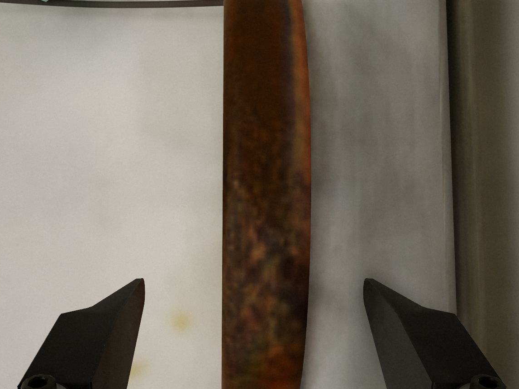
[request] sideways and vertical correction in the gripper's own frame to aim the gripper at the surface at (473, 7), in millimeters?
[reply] In the tool frame, pointing the fingers straight at the surface at (473, 7) calls for a shift of 69 mm right and 69 mm up.
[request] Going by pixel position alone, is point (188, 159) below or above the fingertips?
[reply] Point (188, 159) appears above the fingertips in the 2D image.
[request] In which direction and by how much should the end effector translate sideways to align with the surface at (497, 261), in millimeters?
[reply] About 73 mm right.
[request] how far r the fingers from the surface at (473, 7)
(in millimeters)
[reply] It's 111 mm.
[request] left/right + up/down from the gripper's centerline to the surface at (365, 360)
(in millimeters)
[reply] The move is 34 mm right and 30 mm down.
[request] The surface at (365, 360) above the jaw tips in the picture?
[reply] No.
